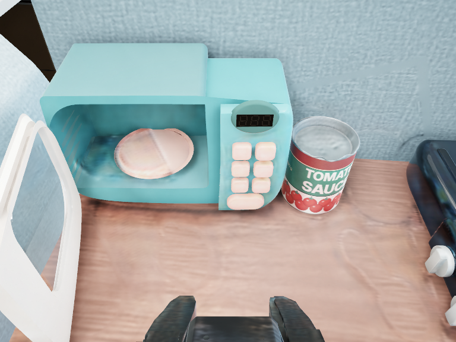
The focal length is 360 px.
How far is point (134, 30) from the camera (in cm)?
36.8
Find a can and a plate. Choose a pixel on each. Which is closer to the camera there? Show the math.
Can: pixel (317, 146), depth ≈ 35.9 cm
Plate: pixel (167, 158), depth ≈ 39.7 cm
Comparison: 35.9 < 39.7
Closer: can
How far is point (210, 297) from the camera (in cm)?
32.5
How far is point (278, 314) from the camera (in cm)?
16.6
